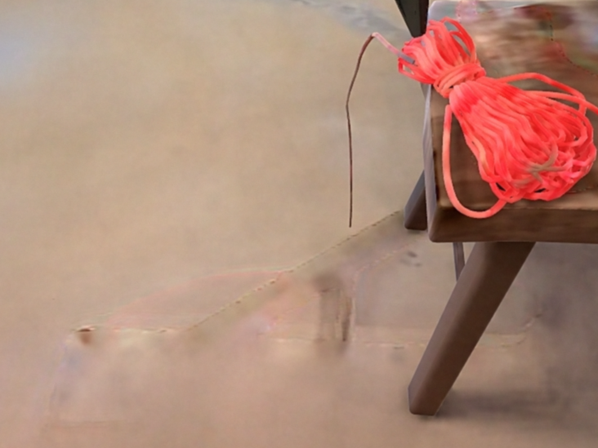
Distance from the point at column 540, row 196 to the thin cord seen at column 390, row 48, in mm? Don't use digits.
One hundred thirty-one millimetres
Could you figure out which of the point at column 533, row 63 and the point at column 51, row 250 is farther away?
The point at column 51, row 250
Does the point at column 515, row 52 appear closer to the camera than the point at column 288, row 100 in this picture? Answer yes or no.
Yes
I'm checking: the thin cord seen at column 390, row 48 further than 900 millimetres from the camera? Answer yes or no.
No
